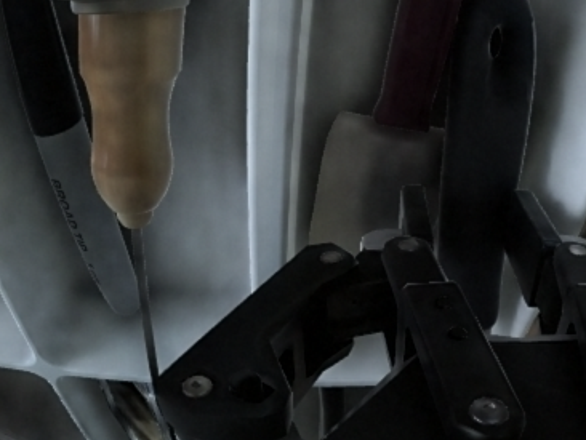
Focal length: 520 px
Along where the gripper points, the separation between its tips and pixel x=365, y=192 is 0.009m.
Along its own axes, the gripper should go toward pixel x=365, y=192 by 0.033m left and 0.004m up.
